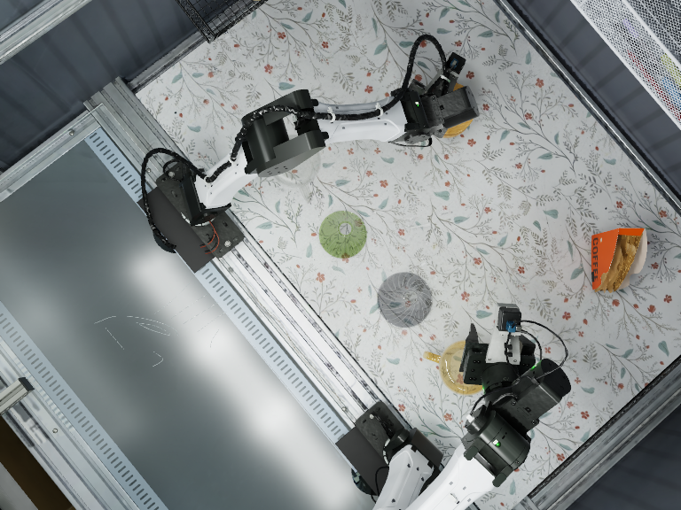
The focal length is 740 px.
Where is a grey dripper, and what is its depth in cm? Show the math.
Pixel: (395, 305)
Edge pixels: (384, 280), (424, 319)
Span in the image = sqrt((424 - 384)^2 + (319 - 280)^2) = 56 px
Actual span ≈ 10.9 cm
Depth = focal length * actual span / span in the image = 740 * 10.9 / 56 = 144.0 cm
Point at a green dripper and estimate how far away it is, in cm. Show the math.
Pixel: (341, 243)
Edge pixels: (343, 210), (343, 258)
Span in the image = 258 - 210 = 48 px
Actual span ≈ 9.4 cm
Depth = focal length * actual span / span in the image = 740 * 9.4 / 48 = 144.9 cm
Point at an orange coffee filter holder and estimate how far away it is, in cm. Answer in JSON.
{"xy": [598, 256], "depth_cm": 146.1}
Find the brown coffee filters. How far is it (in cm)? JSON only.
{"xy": [607, 278], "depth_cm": 144.6}
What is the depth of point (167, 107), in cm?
147.9
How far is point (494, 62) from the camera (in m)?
1.53
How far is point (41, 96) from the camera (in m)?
1.34
